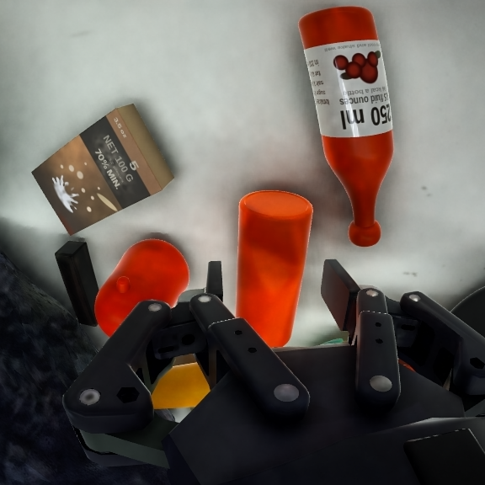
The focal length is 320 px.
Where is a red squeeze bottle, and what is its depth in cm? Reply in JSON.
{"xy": [269, 216], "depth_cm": 13.8}
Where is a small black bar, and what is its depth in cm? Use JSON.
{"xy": [85, 293], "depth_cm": 21.8}
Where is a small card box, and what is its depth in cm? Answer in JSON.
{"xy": [109, 182], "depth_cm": 16.6}
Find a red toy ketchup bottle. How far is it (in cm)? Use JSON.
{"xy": [348, 107], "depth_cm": 10.8}
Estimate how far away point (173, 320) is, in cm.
11.7
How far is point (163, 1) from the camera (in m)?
0.129
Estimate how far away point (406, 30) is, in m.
0.107
